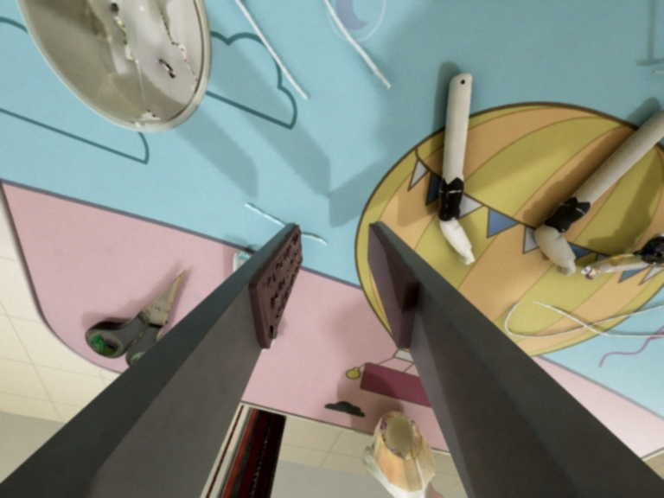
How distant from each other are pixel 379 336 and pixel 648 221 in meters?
0.171

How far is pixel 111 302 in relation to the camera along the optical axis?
0.491ft

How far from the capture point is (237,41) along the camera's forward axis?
0.087m

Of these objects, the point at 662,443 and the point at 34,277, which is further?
the point at 662,443

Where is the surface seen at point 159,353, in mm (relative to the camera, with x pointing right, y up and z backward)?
(-23, -14, -27)

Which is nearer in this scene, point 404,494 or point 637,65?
point 637,65

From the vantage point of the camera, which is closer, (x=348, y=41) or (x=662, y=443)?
(x=348, y=41)

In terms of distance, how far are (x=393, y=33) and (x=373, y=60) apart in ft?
0.039

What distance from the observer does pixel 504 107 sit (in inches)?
3.69

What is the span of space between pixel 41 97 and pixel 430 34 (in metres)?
0.185

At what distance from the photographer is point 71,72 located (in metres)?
0.095

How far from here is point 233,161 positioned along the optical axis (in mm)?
107

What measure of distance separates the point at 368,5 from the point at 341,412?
290 millimetres

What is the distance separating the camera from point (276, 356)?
16.9cm

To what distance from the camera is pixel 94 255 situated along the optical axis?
133mm

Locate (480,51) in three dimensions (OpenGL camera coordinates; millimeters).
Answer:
(64, 85, -86)

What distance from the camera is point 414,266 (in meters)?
0.049

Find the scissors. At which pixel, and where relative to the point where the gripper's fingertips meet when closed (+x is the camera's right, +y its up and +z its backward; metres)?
(144, 326), offset (-0.140, -0.060, -0.050)
